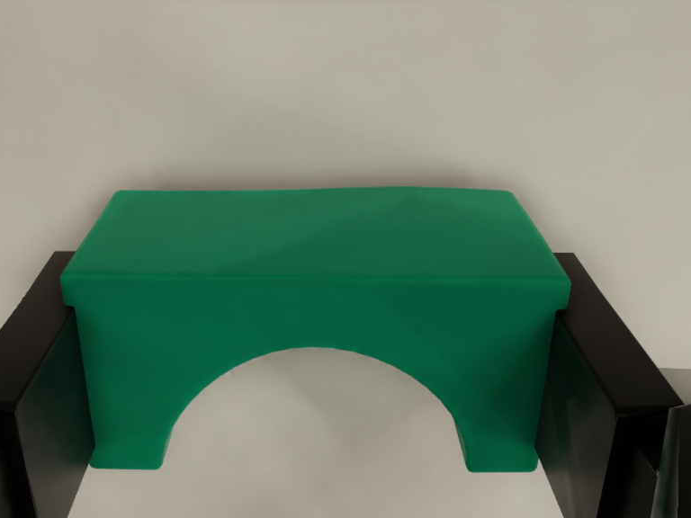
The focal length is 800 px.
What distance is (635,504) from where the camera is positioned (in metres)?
0.08

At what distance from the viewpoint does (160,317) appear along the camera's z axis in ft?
0.31

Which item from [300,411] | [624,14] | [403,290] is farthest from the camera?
[300,411]

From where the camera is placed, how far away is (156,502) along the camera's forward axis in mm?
151

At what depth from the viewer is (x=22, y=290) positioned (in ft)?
0.43

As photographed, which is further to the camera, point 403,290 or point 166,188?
point 166,188

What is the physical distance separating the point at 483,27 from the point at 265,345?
0.185 ft

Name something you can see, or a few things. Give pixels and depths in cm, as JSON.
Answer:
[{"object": "green arch block", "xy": [323, 262], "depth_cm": 9.6}]

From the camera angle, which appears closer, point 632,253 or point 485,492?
point 632,253

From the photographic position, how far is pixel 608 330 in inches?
3.59

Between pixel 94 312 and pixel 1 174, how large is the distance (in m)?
0.04

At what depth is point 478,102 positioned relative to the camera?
0.12 meters

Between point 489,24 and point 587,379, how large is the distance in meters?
0.06

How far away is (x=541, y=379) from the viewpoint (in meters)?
0.10

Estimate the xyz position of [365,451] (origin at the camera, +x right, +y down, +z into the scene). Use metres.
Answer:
(0.004, 0.036, 0.147)

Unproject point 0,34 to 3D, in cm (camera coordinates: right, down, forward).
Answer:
(-5.0, -3.3, 11.3)

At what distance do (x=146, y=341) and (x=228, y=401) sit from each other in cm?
4.9

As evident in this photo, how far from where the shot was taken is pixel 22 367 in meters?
0.08
